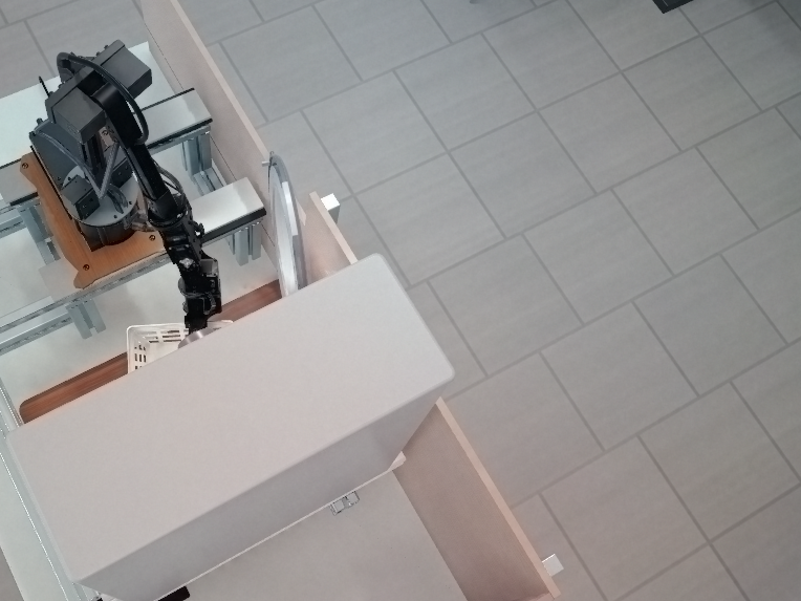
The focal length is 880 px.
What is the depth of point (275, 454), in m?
0.770
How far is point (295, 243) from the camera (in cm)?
100.7
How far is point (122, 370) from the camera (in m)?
1.284
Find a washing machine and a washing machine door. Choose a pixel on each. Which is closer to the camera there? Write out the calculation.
Washing machine: at (234, 470), depth: about 76.2 cm
Washing machine door: at (283, 201), depth: about 104.0 cm
Depths: 76.2 < 104.0
Answer: washing machine
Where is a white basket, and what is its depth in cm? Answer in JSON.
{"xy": [154, 355], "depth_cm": 127.3}
